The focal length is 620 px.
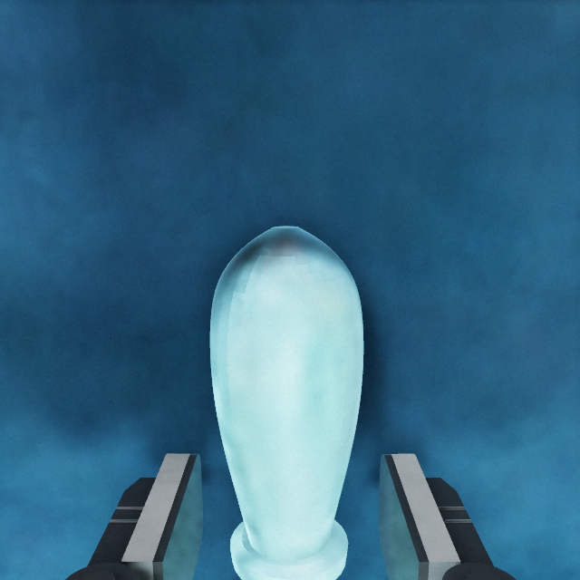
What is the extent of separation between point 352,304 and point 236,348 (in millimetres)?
23

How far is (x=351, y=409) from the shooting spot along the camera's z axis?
11.8cm

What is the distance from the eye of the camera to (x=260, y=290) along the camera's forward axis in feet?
0.359

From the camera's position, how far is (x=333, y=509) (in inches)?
4.96

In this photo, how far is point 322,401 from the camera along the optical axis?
112 mm

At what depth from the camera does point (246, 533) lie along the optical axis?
0.135 meters

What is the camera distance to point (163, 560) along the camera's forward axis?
0.098 m

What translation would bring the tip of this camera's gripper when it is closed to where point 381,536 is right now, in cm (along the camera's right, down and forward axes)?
(2.0, 0.7, 0.2)

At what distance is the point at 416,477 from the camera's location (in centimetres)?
12.1

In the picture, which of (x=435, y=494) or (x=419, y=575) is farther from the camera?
(x=435, y=494)

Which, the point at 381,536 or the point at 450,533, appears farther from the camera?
the point at 381,536

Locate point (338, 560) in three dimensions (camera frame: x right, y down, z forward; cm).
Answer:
(1.0, 5.6, 12.7)

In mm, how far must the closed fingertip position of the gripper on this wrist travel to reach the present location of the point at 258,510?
11

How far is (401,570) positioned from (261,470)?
0.031 m

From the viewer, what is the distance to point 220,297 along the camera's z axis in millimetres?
115

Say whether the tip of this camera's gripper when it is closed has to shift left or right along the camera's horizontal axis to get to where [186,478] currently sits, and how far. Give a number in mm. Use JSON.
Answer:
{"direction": "left", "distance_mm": 20}

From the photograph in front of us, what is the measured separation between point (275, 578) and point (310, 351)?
0.049 metres

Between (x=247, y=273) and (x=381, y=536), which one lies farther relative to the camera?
(x=381, y=536)

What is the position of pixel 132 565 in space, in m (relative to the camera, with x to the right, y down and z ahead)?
(-0.025, 0.044, 0.098)

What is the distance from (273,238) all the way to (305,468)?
44mm

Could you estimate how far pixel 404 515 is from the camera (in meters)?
0.109

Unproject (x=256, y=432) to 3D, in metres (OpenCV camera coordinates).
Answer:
(-0.006, 0.026, 0.114)
